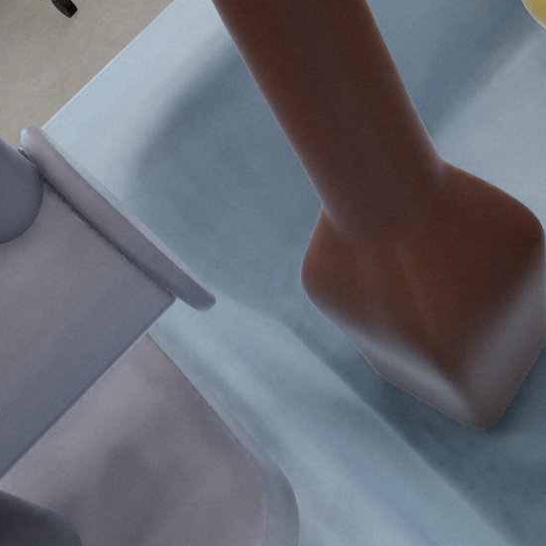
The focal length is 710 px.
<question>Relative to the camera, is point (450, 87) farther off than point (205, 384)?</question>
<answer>Yes</answer>
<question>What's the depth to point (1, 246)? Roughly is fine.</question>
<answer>6 cm</answer>
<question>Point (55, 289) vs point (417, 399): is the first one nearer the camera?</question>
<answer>Yes</answer>
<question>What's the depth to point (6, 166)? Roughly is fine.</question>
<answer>6 cm</answer>
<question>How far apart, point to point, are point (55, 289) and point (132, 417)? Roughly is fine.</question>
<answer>4 cm</answer>
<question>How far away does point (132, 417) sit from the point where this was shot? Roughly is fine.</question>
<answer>10 cm</answer>
